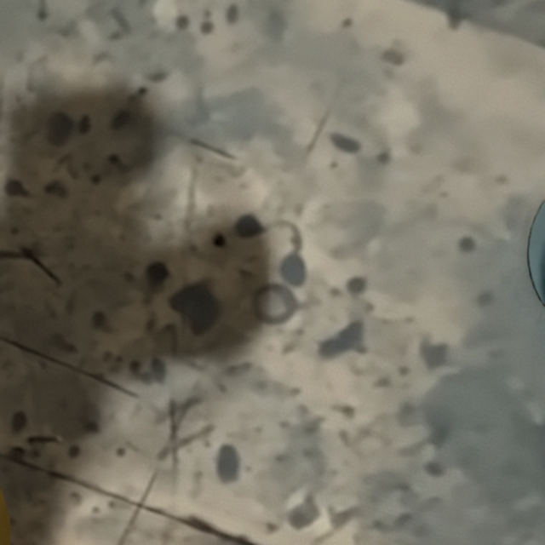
Quick one: depth of the point at (542, 276)? Answer in centimeters.
=> 35 centimetres
Is the point at (542, 223) more remote from the camera than the point at (6, 537)? Yes or no?
=> yes
Range to the point at (538, 232)? Answer in centimeters.
=> 35 centimetres
Estimate the camera's range to the point at (544, 238). Answer in centimeters.
=> 35 centimetres
Report the depth value at the point at (537, 259). Answer in centimeters.
=> 35 centimetres
